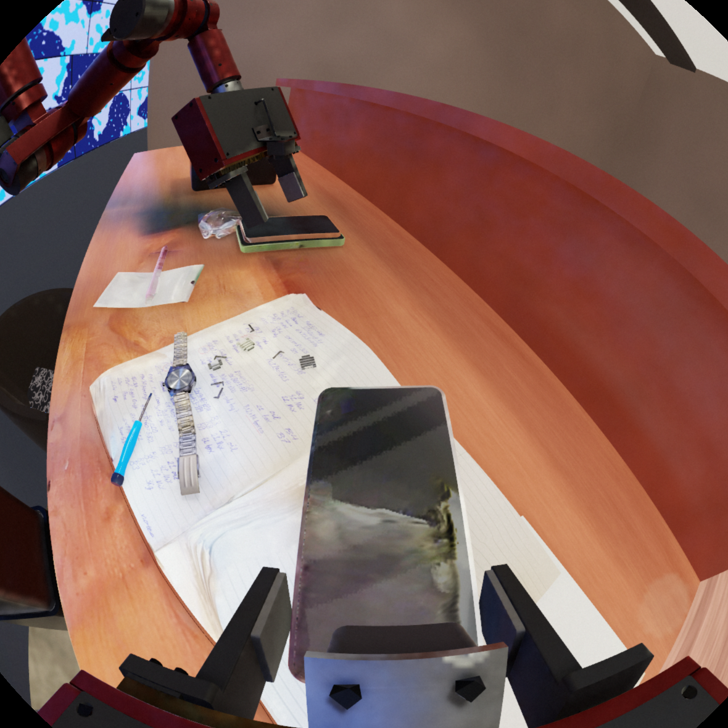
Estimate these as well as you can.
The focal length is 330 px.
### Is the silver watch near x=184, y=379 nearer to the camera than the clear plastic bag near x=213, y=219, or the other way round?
the silver watch

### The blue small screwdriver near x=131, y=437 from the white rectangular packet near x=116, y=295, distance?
22.3 centimeters

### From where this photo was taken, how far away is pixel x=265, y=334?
32.5 centimeters

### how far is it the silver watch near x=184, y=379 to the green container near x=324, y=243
31.0 centimeters

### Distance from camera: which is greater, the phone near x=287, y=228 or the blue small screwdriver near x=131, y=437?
the phone

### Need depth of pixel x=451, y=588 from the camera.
11.0 centimeters

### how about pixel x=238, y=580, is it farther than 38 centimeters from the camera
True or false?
false

